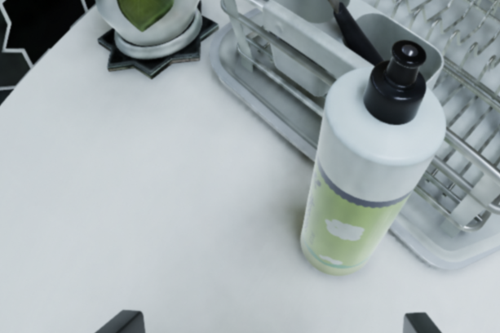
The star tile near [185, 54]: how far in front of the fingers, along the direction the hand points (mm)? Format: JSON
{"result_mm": 301}
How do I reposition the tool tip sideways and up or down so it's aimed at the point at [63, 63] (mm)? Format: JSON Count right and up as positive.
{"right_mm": -273, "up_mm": 181}
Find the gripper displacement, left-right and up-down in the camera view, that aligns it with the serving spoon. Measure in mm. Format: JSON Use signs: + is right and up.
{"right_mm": 46, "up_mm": 143}
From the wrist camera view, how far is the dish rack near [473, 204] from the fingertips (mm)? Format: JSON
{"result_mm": 204}
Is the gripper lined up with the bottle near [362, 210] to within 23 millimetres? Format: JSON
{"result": false}
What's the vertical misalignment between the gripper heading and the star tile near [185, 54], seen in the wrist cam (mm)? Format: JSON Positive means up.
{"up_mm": 178}
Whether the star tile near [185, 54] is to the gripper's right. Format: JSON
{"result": false}
